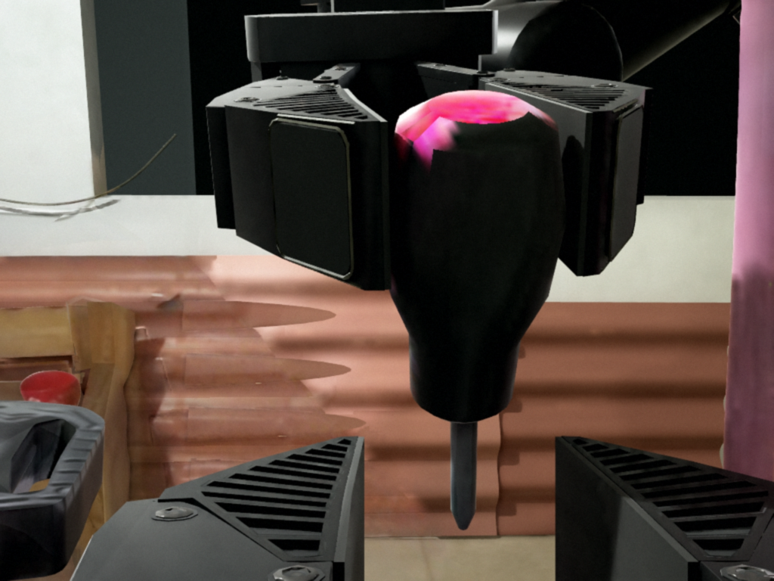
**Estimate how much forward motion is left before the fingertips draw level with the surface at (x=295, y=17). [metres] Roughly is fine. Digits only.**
0.09

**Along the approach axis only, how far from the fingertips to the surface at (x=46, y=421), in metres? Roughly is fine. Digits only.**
0.13

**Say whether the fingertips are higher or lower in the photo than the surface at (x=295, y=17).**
lower

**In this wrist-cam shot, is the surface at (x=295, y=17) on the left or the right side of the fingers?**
left

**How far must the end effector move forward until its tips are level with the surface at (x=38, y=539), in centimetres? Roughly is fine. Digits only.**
8

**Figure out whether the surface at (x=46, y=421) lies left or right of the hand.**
left

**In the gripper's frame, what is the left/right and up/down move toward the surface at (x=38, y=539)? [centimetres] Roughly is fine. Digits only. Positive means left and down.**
(+11, +3)

